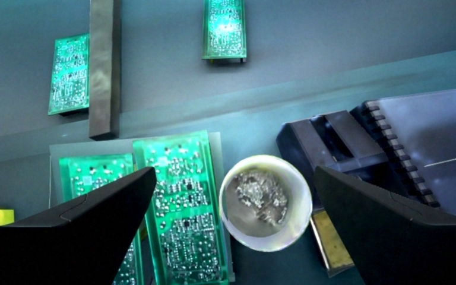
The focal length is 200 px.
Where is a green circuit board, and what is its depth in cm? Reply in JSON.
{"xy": [222, 15], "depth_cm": 39.7}
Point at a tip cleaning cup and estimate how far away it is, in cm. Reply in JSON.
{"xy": [276, 191], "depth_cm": 27.1}
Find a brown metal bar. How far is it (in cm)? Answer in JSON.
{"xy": [104, 60], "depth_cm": 36.5}
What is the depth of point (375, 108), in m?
0.216
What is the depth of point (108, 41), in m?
0.380
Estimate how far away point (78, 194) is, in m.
0.224
